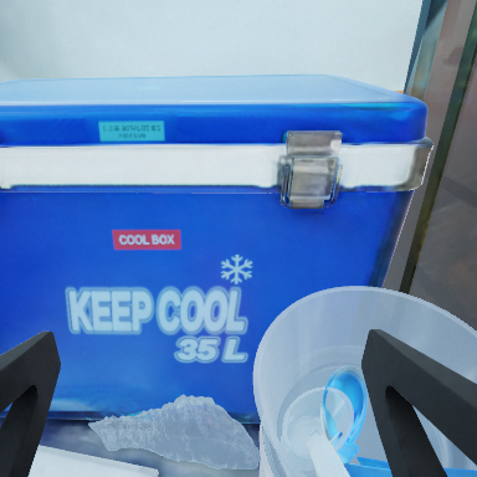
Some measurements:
In the plane perpendicular to the gripper's axis, the tool must move to align with the crumpled plastic bag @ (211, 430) by 0.4 cm right and 30.1 cm down.
Only counting the approach direction, the crumpled plastic bag is forward of the fingertip plane by 19.0 cm.
The lateral offset of point (353, 154) from the gripper fingertips is 11.6 cm right.
The side of the gripper that point (170, 152) is on is the left.
Looking down the gripper's axis, the fingertips are behind point (170, 152) by 22.4 cm.
The remaining forward travel before the fingers are even with point (353, 154) is 22.7 cm.
